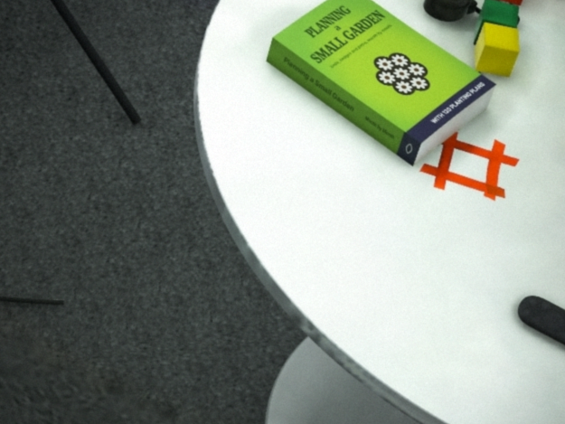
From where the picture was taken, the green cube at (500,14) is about 9.3 ft away.
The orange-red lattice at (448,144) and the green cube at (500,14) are 0.8 ft apart.
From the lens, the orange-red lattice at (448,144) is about 8.9 ft away.
